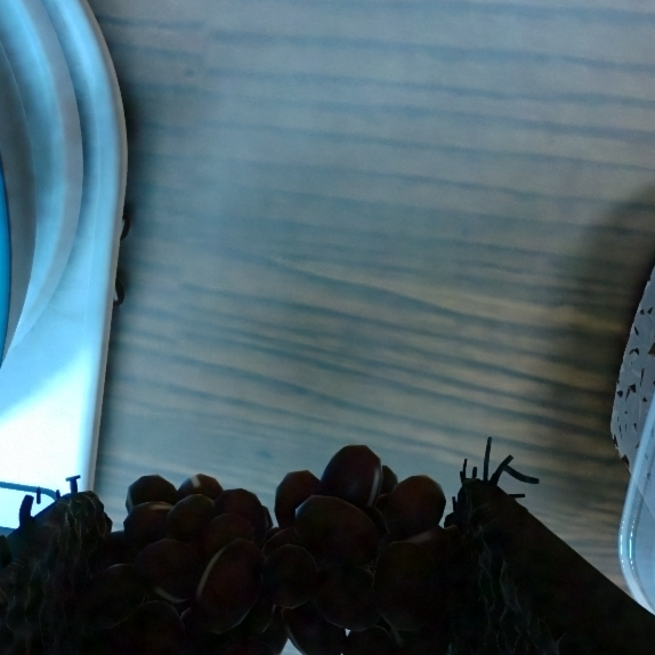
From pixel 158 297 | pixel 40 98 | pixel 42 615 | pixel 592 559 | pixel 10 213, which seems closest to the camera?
pixel 42 615

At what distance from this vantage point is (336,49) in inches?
8.21

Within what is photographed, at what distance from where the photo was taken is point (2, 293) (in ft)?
0.384

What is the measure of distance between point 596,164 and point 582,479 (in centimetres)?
9.8

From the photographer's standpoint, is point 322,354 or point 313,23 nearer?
point 313,23

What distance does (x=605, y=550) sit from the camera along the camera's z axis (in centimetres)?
25.8

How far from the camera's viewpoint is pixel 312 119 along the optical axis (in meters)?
0.214

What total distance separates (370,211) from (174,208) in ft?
0.181

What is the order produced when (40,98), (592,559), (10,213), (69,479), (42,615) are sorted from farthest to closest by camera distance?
(592,559), (40,98), (10,213), (69,479), (42,615)

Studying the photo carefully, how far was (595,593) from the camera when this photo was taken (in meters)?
0.067

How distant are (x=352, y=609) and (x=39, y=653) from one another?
0.031 m

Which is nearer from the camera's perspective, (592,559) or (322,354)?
(322,354)

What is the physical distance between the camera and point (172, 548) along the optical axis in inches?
3.31

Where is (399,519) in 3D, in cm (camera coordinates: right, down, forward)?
(0.8, 2.1, 8.6)

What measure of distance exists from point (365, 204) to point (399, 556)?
0.152 meters

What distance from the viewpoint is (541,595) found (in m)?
0.064

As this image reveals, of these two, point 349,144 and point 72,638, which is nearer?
point 72,638

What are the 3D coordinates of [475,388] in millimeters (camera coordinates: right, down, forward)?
(45, 18, 239)

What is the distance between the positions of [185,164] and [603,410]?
0.144 metres

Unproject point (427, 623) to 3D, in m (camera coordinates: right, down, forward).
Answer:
(0.011, 0.032, 0.085)

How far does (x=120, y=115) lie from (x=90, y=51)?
1.7 centimetres

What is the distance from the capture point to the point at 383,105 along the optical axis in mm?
213

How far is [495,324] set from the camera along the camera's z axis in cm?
23.3
